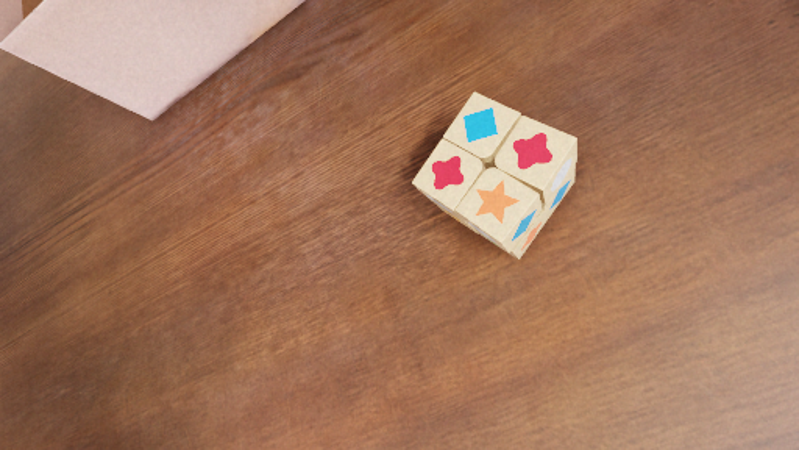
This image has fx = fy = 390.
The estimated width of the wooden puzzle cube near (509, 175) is 6.3 cm.
